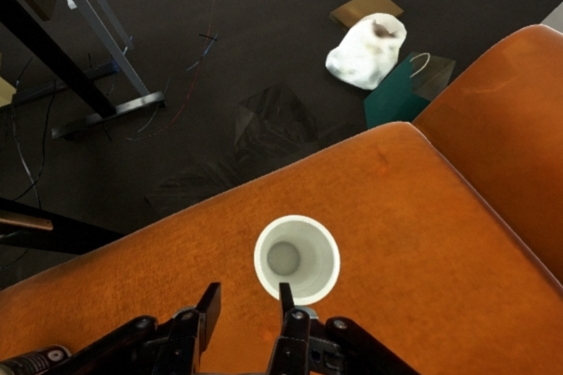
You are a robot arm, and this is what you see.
Projected onto the approach axis, the distance from the fingertips to point (312, 270) comes to 11.8 cm.
Depth-wise, along the approach, point (28, 356) lies in front of the fingers by 12.8 cm.
Relative to the end effector, point (312, 270) falls on the right.
Point (382, 263) lies ahead of the gripper tips, along the gripper axis, by 20.2 cm.
The alignment correction needed for point (28, 356) in the gripper frame is 31.8 cm left and 15.0 cm down.
